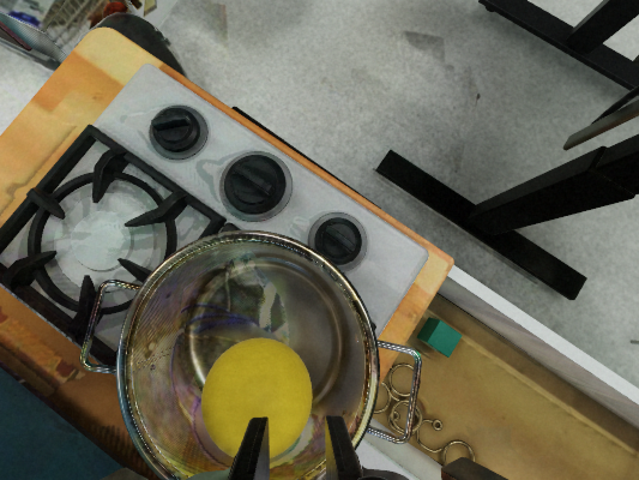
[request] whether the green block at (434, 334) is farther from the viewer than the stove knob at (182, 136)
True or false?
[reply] True
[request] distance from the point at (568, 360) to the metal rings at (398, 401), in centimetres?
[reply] 15.6 centimetres
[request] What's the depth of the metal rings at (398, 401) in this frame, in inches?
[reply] 12.8 inches
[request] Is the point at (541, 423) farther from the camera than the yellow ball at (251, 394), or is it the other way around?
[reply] The point at (541, 423)
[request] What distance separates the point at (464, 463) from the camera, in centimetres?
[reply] 6.9 centimetres
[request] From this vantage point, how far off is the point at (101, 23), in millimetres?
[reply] 752 millimetres
